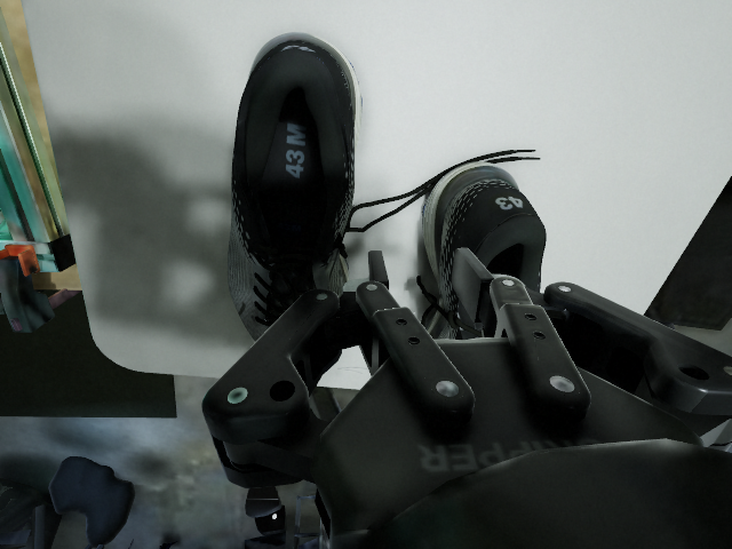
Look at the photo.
Is the gripper going to be short of the black shoelace at (426,184) even after moving 0.2 m in the direction it points? Return a boolean.
False
The surface at (269,36), relative to the gripper: left side or right side?
left
What distance along the pointing axis separates the jaws from the surface at (189,100)? [metres] Leave out the unit.
0.141
Along the approach axis only, how far from the fingertips to the surface at (269,36)? [metres] Leave out the unit.
0.143
Tell the distance of the fingers tips to the surface at (182,262). [metres] Leave out the unit.
0.249
Left or right: where is the black shoelace at (426,184) relative to the jaws?
right
You're looking through the wrist camera. How would you move to aim straight at the surface at (189,100)? [metres]
0.160 left, 0.082 up
